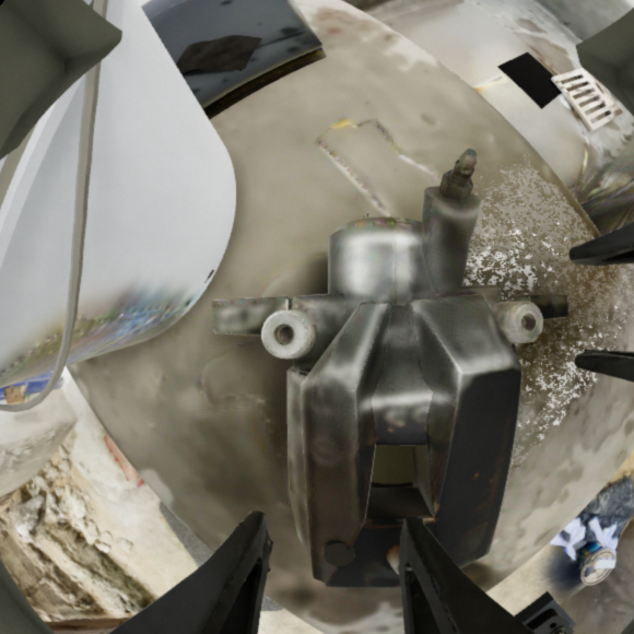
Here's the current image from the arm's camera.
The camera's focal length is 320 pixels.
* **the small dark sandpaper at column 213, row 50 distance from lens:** 16.7 centimetres
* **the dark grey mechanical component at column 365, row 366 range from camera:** 9.8 centimetres
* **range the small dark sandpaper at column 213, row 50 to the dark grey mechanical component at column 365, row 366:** 23.3 centimetres
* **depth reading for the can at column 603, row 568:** 63.8 centimetres
